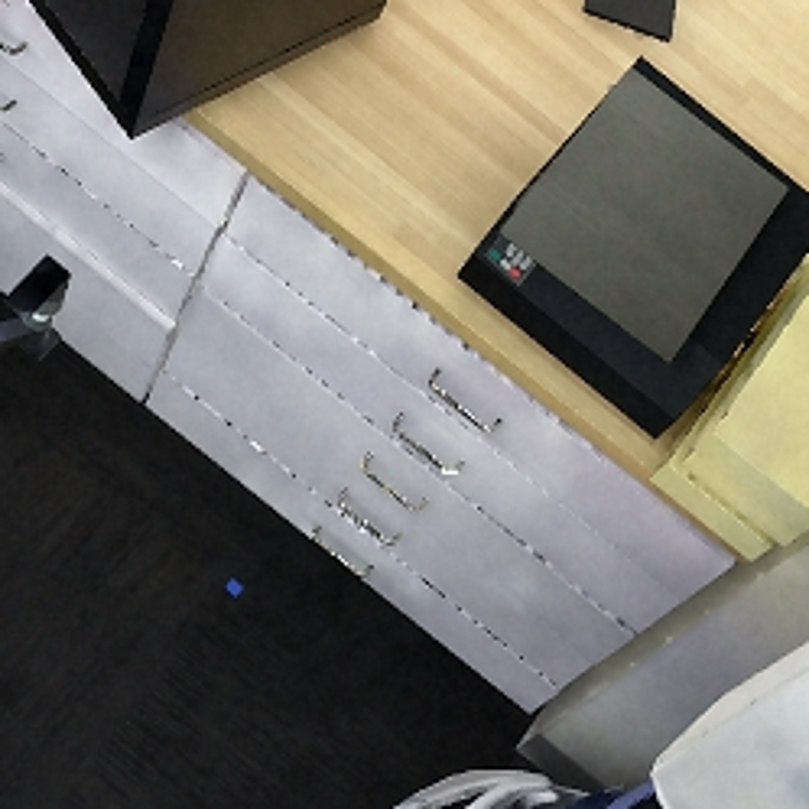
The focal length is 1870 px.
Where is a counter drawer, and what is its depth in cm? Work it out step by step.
Location: (661, 524)
Opposite edges: (237, 203), (710, 581)
Apparent span = √((710 − 237)² + (581 − 203)²) = 605 px
Real span ≈ 76.3 cm
Depth = focal length × real span ÷ apparent span = 1870 × 76.3 ÷ 605 = 235.8 cm
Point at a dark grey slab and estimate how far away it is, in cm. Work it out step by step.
Location: (641, 170)
Opposite edges: (564, 149), (728, 275)
Apparent span = √((728 − 564)² + (275 − 149)²) = 207 px
Real span ≈ 24.5 cm
Depth = focal length × real span ÷ apparent span = 1870 × 24.5 ÷ 207 = 221.3 cm
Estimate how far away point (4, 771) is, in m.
2.739
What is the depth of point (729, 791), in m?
2.061
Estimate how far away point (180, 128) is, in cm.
232.3
